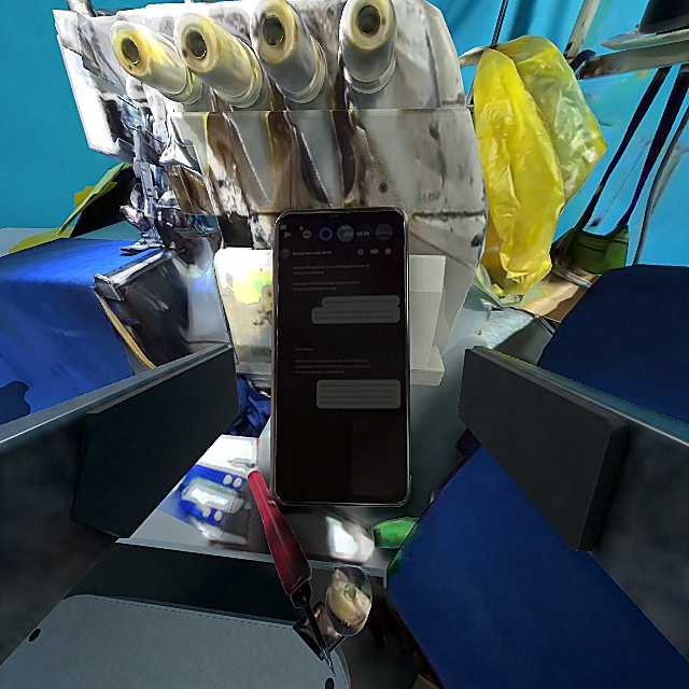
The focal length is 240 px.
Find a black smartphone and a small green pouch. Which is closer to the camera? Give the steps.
Black smartphone: pixel (357, 318), depth: about 12.9 cm
Small green pouch: pixel (587, 259), depth: about 33.0 cm
Depths: 12.9 < 33.0
Closer: black smartphone
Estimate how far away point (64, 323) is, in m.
0.132
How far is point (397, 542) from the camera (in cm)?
11.1
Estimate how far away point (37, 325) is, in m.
0.134
